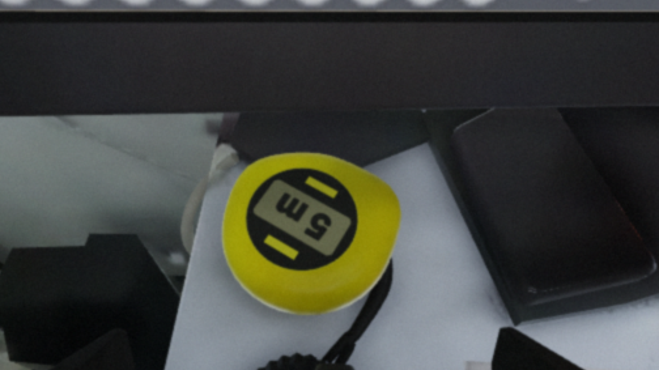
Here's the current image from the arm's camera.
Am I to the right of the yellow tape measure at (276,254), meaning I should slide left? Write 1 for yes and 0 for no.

1

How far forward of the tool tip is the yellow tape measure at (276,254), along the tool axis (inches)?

1.7

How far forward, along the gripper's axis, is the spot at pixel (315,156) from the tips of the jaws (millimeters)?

78

